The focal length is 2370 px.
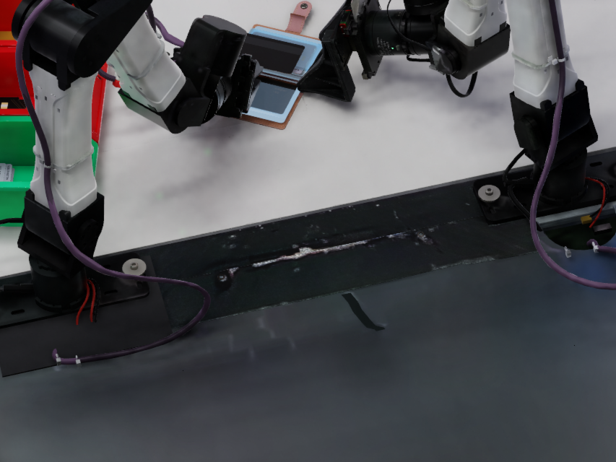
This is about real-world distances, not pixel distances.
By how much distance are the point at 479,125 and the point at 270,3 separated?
351 mm

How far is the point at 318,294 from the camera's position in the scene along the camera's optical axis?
2.767m

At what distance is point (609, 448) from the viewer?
2602 mm

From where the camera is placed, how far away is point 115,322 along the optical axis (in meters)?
2.745

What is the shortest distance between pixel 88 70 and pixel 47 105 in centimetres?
7.6

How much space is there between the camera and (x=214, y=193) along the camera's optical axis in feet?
9.466

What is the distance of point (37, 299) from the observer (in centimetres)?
275.4

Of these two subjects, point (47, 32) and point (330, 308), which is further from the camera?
point (330, 308)

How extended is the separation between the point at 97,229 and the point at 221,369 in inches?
8.38

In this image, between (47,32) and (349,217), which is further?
(349,217)

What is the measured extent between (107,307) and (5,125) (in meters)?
0.278

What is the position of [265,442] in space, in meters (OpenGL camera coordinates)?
(-0.047, -0.233, -2.623)

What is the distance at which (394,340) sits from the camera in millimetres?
2717

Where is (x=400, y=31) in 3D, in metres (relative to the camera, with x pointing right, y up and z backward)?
(0.113, 0.244, -2.907)

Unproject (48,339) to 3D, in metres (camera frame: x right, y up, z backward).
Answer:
(-0.299, -0.125, -2.730)

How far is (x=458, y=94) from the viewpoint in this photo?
2869mm

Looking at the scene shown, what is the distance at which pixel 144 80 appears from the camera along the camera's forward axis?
8.743 ft

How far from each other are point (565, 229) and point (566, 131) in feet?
0.438

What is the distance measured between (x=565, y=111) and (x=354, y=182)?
0.285 metres

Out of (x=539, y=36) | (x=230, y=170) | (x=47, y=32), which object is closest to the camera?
(x=47, y=32)

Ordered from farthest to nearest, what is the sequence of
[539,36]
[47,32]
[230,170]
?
[230,170] → [539,36] → [47,32]

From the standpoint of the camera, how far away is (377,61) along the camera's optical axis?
2.964m
